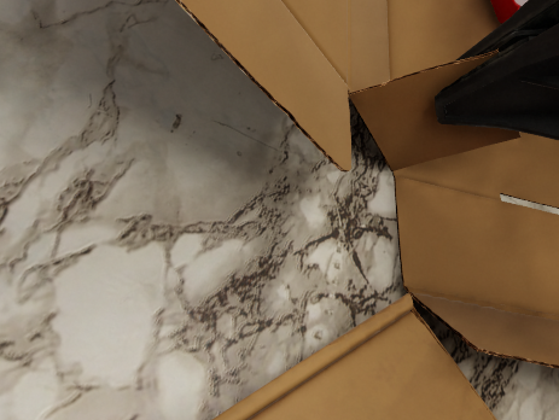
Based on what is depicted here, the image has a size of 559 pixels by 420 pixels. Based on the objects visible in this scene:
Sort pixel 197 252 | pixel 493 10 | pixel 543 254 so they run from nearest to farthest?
1. pixel 197 252
2. pixel 543 254
3. pixel 493 10

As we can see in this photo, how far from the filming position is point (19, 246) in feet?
0.721

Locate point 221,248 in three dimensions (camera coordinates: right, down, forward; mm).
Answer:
(-24, 16, 246)

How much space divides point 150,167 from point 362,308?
0.109 metres

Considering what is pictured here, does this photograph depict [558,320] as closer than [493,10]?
Yes

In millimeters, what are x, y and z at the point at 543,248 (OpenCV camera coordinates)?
(131, 19, 298)

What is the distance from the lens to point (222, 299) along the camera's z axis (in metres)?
0.234

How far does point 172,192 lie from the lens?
252 mm

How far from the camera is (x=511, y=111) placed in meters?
0.245

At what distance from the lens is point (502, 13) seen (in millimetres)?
372

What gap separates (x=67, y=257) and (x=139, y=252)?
0.027 m

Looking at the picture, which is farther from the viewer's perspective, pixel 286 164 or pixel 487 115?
pixel 286 164

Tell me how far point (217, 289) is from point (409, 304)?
0.245 feet

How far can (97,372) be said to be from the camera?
0.206m

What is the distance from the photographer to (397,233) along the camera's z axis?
27.5cm

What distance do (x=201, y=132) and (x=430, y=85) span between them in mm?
100

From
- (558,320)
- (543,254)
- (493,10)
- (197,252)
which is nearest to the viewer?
(197,252)

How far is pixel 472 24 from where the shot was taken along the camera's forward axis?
37.2 centimetres

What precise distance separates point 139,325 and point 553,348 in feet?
0.514

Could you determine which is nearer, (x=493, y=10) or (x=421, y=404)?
(x=421, y=404)

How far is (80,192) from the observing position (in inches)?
9.39

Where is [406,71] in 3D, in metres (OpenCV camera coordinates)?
(0.068, -0.074, 0.332)

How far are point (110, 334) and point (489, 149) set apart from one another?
0.219 metres
